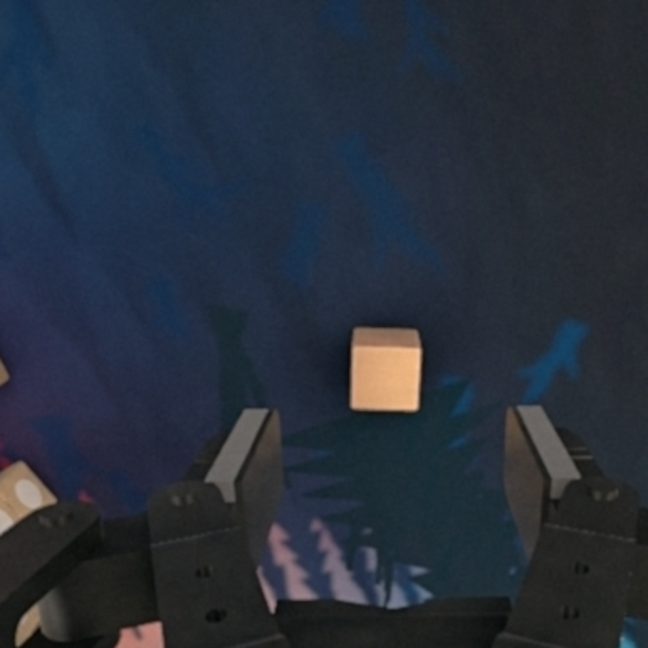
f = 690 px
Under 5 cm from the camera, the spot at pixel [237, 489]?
nope
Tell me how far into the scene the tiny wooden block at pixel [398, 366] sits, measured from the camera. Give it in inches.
Somewhere near 7.9 in.
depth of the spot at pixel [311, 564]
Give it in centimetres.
24.3 cm from the camera.
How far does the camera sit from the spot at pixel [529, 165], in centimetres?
The depth is 20.2 cm.
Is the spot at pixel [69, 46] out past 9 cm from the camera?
yep
